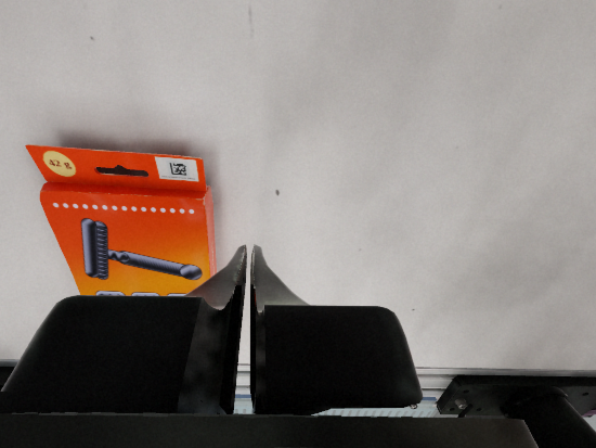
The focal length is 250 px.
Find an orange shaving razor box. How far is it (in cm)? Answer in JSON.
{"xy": [121, 246], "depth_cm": 17.2}
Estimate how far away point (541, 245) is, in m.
0.207
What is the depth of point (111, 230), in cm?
16.5
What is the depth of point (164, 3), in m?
0.129
